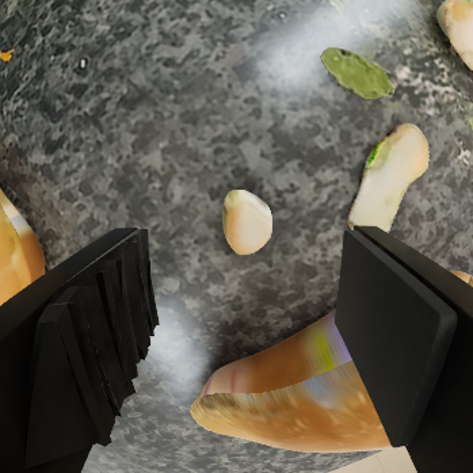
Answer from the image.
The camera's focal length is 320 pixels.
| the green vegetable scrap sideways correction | right: 0.05 m |
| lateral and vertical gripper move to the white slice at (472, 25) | right: 0.10 m and up: 0.10 m |
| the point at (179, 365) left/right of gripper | left |
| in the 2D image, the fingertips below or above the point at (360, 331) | above |
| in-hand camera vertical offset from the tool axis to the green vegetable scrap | up: 0.07 m |
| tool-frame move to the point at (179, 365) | left: 0.04 m, down: 0.08 m and forward: 0.06 m |
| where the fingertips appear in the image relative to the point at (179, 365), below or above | above |
